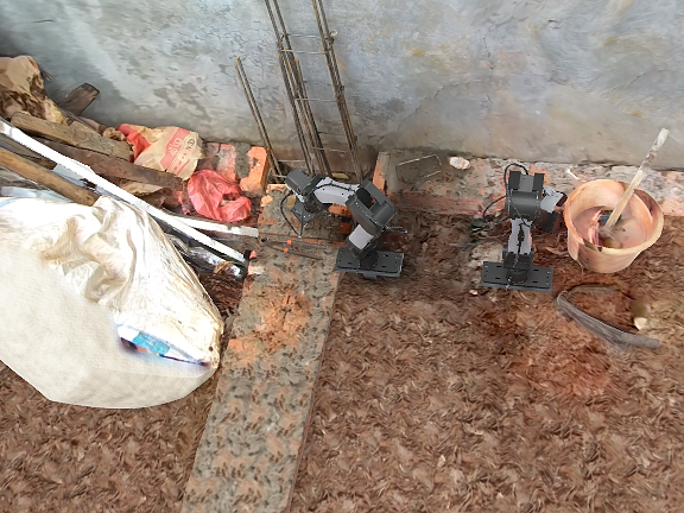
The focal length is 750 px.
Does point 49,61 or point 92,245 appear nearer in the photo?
point 92,245

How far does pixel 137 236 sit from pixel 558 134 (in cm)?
134.2

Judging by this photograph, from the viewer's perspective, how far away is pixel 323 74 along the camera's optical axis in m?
2.303

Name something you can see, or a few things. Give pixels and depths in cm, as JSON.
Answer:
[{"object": "torn paper bag", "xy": [149, 153], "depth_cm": 263.1}, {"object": "large white sack", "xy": [122, 289], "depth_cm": 219.0}, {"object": "orange-tan bucket", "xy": [621, 245], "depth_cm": 222.0}, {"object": "weathered wooden plank", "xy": [45, 127], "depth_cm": 244.8}, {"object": "rusty steel rebar cage", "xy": [333, 78], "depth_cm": 218.9}, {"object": "grey hose", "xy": [619, 336], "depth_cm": 214.5}]

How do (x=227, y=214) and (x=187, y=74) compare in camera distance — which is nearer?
(x=187, y=74)

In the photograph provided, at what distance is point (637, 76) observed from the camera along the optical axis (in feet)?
6.757

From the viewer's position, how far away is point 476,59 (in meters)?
2.122

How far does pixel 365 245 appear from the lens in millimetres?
2227

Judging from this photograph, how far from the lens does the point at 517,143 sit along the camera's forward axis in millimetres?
2419

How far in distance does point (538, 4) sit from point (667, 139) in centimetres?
66.9

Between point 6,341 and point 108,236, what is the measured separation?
415mm

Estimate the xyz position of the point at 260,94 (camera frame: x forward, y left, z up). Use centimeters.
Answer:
(245.8, 26.6, 53.1)

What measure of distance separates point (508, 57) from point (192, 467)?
1470mm

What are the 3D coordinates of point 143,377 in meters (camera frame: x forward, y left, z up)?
(2.146, 0.568, -0.344)

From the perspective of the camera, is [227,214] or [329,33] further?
[227,214]

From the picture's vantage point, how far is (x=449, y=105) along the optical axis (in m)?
2.318

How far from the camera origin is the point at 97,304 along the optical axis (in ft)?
6.921

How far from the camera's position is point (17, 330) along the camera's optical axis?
1.994m
